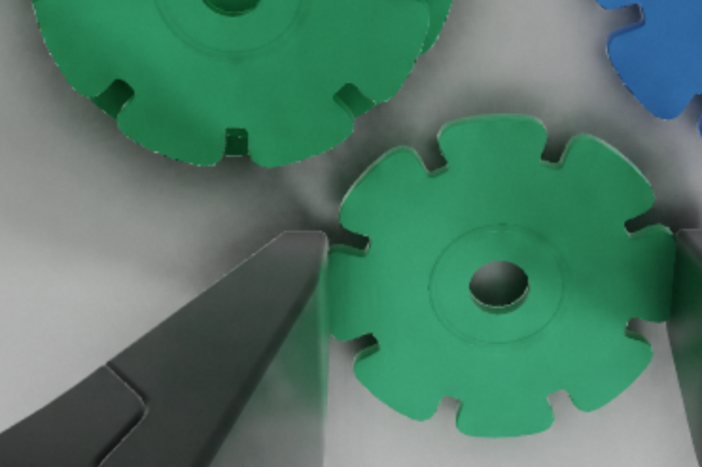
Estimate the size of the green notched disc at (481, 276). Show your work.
Real span ≈ 3.2 cm
Edge pixels: (329, 276), (673, 276)
Span in the image = 673 - 329 = 344 px
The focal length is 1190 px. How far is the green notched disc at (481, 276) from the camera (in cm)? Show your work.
Depth = focal length × real span / span in the image = 1190 × 3.2 / 344 = 11.1 cm
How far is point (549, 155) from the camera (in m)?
0.109
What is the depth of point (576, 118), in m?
0.107
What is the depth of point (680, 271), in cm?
10.7
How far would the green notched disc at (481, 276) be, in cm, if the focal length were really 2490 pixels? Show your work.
Depth = focal length × real span / span in the image = 2490 × 3.2 / 344 = 23.2 cm
